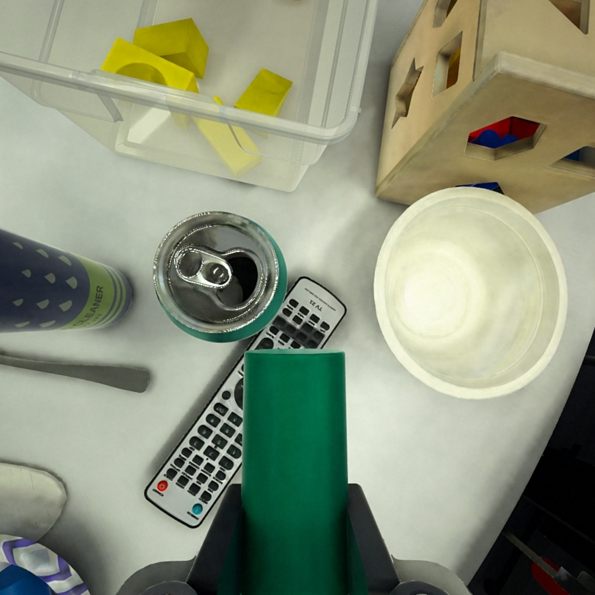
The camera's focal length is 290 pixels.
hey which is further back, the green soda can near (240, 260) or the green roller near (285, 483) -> the green soda can
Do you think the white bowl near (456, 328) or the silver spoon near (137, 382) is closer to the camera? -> the silver spoon
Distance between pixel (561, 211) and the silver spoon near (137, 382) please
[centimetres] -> about 42.9 cm
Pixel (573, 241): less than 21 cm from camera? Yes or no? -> no
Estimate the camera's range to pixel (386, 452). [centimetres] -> about 25.5 cm
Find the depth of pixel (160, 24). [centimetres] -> about 23.9 cm
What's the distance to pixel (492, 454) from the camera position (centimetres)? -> about 26.8 cm
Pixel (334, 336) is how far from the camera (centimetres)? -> about 25.6 cm
